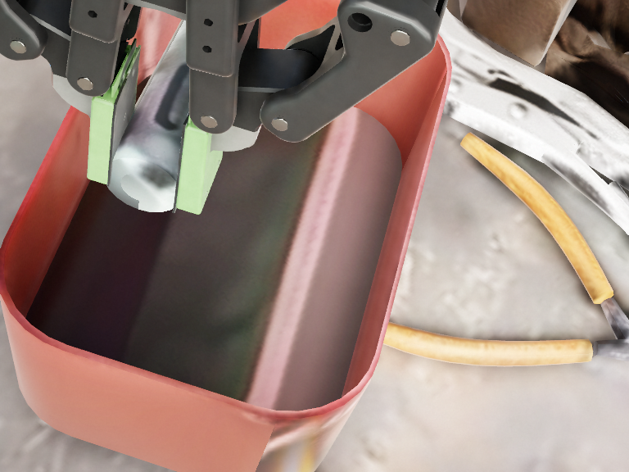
### How far is the orange handled pliers @ (581, 262) located from the spot at pixel (237, 134)?
A. 35 centimetres
B. 24 centimetres
B

### Can you tell how far the orange handled pliers @ (581, 262) is from the camera?
A. 59 centimetres
B. 110 centimetres
C. 205 centimetres
D. 32 centimetres
A

### Straight-line distance, the spot at pixel (101, 80) to the spot at pixel (96, 16)?
A. 6 centimetres
B. 3 centimetres
C. 4 centimetres
D. 9 centimetres
B

